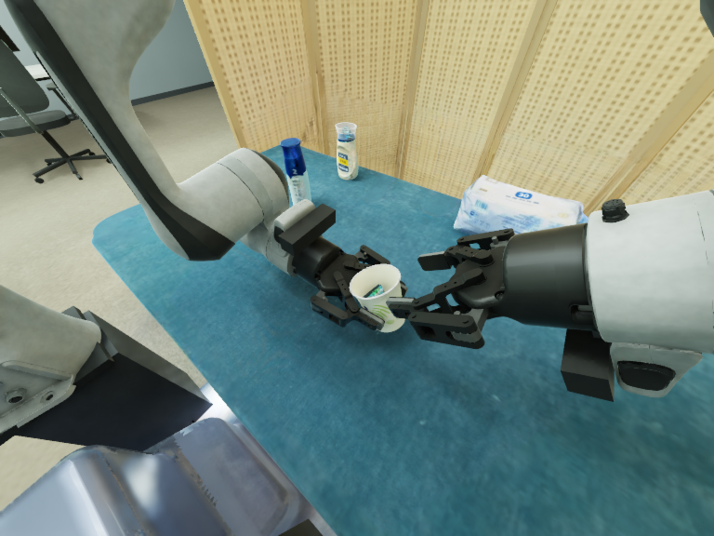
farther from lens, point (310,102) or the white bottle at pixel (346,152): point (310,102)
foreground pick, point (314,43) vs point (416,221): point (416,221)
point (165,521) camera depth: 0.289 m
